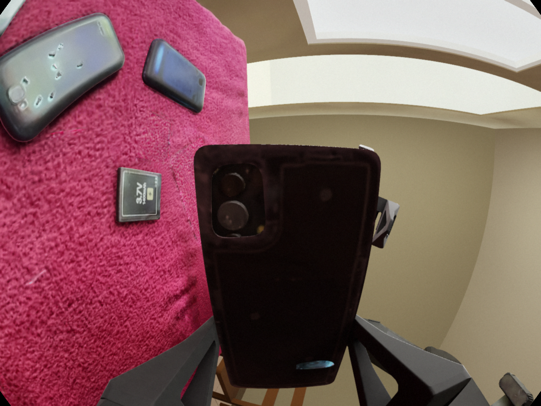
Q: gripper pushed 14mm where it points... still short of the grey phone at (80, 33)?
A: yes
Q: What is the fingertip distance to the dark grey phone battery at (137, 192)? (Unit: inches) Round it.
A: About 6in.
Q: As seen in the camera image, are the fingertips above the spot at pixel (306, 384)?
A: Yes.
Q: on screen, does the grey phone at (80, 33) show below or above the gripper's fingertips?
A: The grey phone at (80, 33) appears above the gripper's fingertips in the camera image.
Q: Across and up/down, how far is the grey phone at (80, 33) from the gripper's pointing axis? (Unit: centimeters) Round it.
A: It's 15cm to the left and 19cm up.
